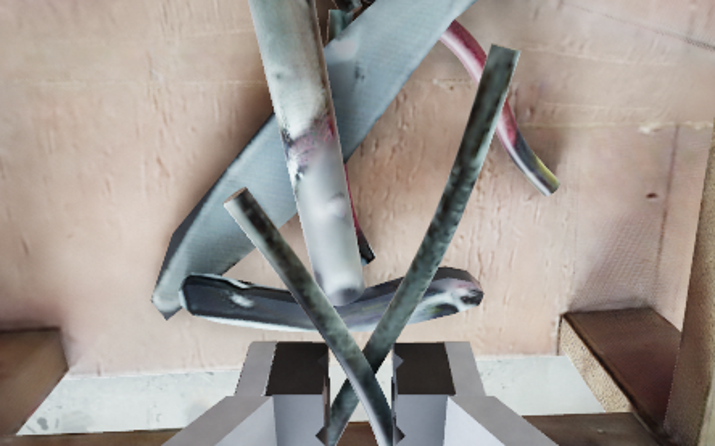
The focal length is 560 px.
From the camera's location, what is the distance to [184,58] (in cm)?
23.6

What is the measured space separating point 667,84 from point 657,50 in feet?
0.052

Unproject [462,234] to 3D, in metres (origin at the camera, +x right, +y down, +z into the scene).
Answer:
(0.050, 0.005, 0.263)

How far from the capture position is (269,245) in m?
0.091

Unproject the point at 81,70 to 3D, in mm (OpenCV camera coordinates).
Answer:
(-116, -64, 235)

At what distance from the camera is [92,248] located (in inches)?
10.11

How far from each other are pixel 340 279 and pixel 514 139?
0.095 meters

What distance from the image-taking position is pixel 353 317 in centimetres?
24.7

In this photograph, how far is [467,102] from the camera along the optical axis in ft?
0.806

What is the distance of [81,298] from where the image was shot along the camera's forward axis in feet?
0.863

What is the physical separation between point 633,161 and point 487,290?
0.295 ft

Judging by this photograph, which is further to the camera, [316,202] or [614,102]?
[614,102]

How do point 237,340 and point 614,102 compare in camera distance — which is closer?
point 614,102

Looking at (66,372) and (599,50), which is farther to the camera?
(66,372)

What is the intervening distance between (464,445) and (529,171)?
0.583 feet

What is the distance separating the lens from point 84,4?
0.750ft

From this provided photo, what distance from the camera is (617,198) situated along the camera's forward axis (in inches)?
10.27

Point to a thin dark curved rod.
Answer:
[240, 208]
